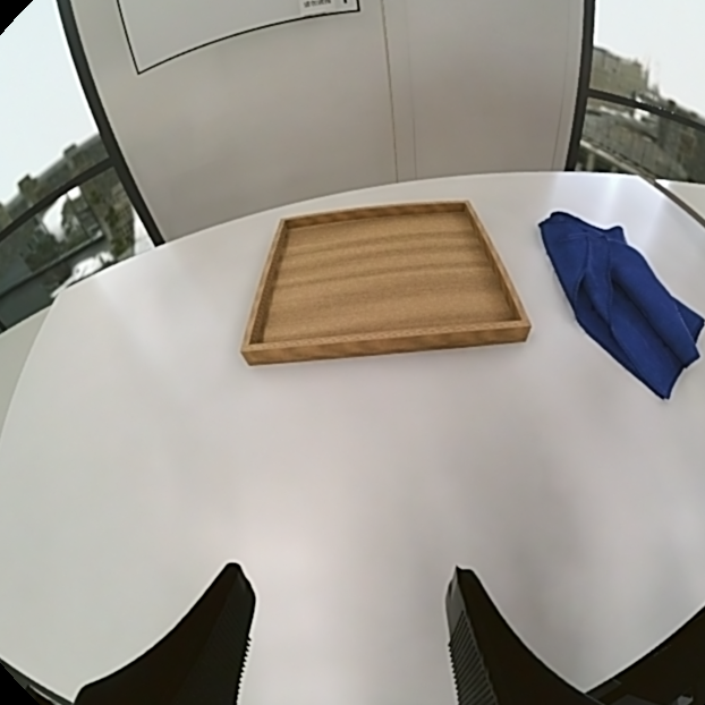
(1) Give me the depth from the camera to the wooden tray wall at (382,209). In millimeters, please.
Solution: That's 463 mm.
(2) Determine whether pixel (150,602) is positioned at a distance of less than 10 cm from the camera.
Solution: no
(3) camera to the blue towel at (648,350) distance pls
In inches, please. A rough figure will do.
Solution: Around 11 in.
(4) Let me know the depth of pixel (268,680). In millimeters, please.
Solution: About 160 mm.
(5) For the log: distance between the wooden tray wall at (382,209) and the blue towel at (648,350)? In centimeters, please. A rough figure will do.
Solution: roughly 40 cm
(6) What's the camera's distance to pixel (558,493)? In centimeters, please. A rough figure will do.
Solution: The depth is 22 cm.
